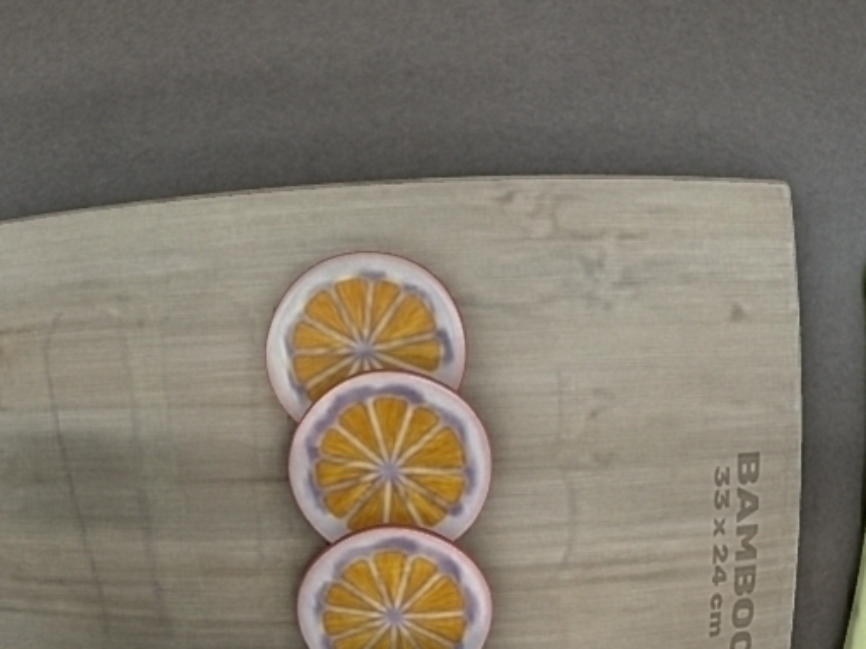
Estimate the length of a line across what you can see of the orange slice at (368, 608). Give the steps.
Real size ≈ 5.6 cm
Edges: (297, 608), (493, 608)
Apparent size = 493 − 297 = 196 px
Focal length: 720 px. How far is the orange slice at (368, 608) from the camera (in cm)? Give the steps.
Depth = focal length × real size / apparent size = 720 × 5.6 / 196 = 20.6 cm
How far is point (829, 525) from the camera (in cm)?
22.4
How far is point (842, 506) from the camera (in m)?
0.224
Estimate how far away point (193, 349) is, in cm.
19.7
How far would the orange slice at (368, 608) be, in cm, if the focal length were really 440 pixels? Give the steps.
Depth = focal length × real size / apparent size = 440 × 5.6 / 196 = 12.6 cm
